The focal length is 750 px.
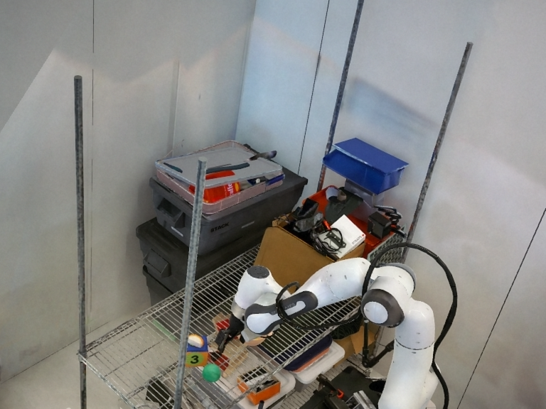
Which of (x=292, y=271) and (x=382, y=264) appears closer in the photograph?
(x=382, y=264)

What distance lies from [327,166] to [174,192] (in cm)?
68.5

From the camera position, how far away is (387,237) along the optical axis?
10.360 feet

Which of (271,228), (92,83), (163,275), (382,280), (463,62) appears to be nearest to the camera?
(382,280)

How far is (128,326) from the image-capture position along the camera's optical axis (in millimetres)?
2835

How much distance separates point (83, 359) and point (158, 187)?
916 mm

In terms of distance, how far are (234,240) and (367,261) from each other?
1.489 metres

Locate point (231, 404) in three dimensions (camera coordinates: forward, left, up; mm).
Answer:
(2621, 145, -698)

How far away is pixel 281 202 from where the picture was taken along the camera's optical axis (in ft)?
11.682

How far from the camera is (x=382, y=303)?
1990mm

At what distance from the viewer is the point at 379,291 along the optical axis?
6.596 feet

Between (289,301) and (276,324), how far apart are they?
9.3 centimetres

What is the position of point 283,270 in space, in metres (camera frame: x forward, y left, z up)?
(3.114, -0.043, -0.272)

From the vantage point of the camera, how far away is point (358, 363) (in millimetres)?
3654

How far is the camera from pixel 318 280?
84.15 inches

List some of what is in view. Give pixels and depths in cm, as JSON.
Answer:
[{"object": "blue plastic bin", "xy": [355, 168], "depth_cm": 312.5}, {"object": "white box", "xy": [355, 236], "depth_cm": 304.9}]

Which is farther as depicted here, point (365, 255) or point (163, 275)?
point (163, 275)

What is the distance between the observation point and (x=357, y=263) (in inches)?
81.93
